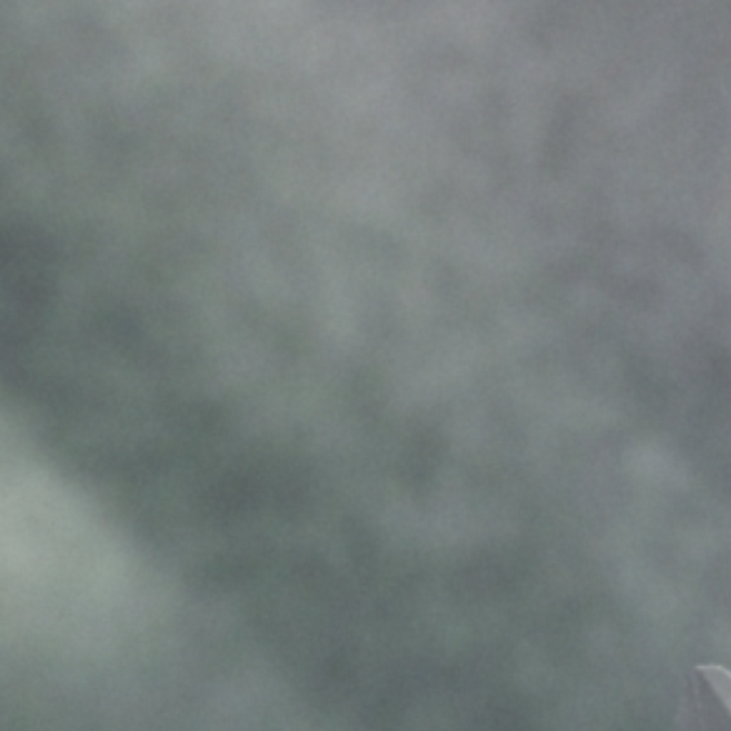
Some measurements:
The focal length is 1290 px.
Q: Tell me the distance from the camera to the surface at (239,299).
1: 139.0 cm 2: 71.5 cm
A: 2
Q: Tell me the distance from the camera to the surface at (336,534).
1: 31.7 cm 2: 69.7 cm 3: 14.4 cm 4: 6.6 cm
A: 2
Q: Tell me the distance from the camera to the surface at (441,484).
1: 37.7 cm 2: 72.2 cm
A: 2
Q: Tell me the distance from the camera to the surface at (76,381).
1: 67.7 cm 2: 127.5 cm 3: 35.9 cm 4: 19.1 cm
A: 1
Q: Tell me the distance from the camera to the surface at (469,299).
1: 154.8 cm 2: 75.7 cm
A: 2
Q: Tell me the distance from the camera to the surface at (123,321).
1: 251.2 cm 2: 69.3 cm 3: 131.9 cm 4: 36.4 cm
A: 2
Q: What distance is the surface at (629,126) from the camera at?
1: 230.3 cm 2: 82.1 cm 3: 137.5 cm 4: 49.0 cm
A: 2
